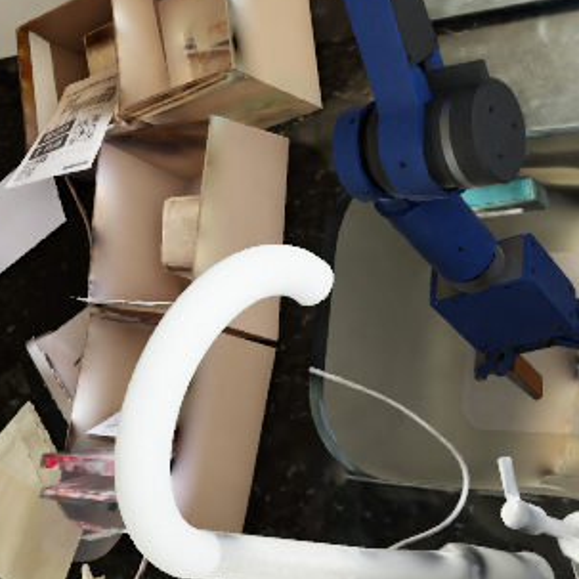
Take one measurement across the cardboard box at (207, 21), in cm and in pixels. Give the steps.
Physical size ≈ 17.8 cm
Endpoints: (115, 26), (311, 16)
Size in pixels = √((311 - 115)² + (26 - 16)²) = 196 px
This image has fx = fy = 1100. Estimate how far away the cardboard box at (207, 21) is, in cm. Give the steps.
Depth = focal length × physical size / size in pixels = 1100 × 17.8 / 196 = 99.9 cm
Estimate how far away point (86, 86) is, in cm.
107.1
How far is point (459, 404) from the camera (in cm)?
107.2
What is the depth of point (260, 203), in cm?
98.0
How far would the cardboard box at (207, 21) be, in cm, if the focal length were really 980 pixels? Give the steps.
Depth = focal length × physical size / size in pixels = 980 × 17.8 / 196 = 89.0 cm
